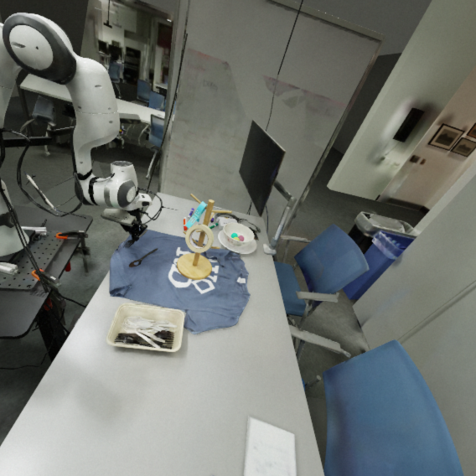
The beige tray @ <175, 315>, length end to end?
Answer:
8.7 inches
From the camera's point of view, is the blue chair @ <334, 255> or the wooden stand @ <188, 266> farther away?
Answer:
The blue chair
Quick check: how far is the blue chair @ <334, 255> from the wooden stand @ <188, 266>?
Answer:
37.9 inches
